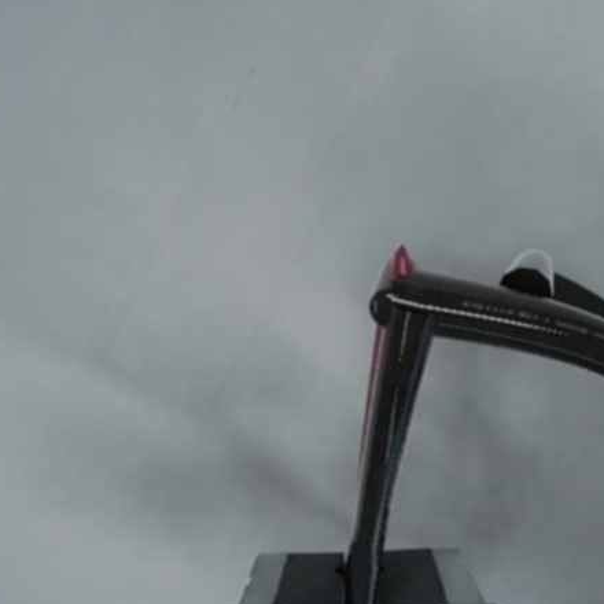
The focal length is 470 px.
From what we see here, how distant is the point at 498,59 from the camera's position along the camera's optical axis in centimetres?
8.9

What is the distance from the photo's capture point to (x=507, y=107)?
92 millimetres

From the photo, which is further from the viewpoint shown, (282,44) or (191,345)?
(191,345)

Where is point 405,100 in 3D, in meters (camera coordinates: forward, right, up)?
(0.093, 0.021, 0.041)

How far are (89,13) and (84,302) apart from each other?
0.061 m

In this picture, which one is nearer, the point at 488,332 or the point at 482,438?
the point at 488,332

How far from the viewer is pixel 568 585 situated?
0.427 feet

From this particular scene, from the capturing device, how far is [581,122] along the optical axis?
0.301 feet

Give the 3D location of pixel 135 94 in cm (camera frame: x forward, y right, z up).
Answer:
(9.7, -3.4, 4.3)

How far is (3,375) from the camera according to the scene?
0.121 meters

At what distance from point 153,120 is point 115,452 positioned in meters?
0.082

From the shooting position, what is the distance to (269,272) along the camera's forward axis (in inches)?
4.22

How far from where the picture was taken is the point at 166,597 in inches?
5.53

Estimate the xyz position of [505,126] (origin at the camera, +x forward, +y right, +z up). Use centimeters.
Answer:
(9.3, 4.2, 3.6)

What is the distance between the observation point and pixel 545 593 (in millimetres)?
132

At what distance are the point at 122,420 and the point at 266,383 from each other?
0.038 metres

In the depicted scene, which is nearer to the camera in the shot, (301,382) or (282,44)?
(282,44)

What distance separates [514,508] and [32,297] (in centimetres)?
13.1

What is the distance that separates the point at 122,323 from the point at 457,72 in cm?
9.2

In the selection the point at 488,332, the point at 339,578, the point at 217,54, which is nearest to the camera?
the point at 488,332

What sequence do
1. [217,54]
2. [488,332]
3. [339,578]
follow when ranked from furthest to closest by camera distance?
1. [217,54]
2. [339,578]
3. [488,332]

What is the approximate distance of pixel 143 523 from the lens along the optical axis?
133 millimetres

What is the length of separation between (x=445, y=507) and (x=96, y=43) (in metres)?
0.135
